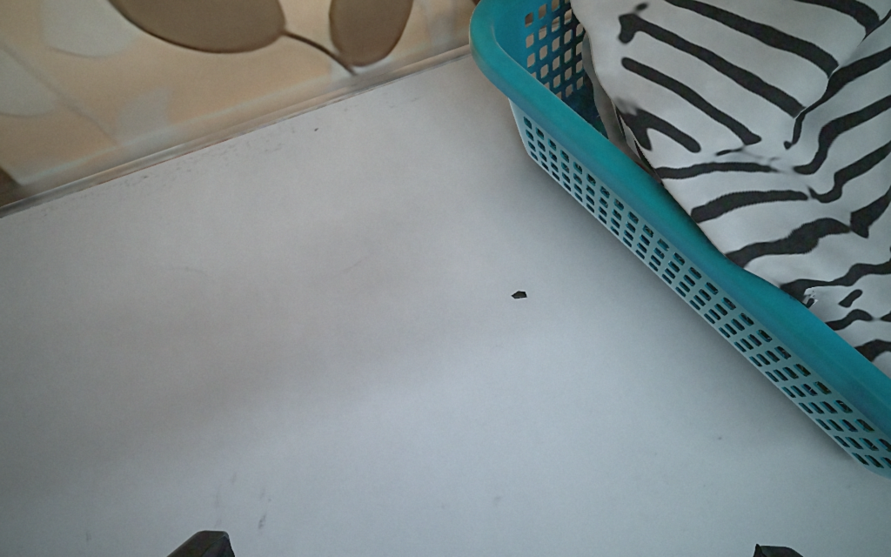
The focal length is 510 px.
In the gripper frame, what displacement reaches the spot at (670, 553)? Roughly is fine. The gripper should go 0.10 metres right, 0.15 metres down and 0.13 metres forward.
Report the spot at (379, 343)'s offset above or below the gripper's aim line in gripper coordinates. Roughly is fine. Go 0.08 metres down.
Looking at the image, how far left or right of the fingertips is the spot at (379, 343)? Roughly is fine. About 0.06 metres left, I think.
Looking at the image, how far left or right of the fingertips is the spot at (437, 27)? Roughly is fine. About 0.03 metres left, I think.
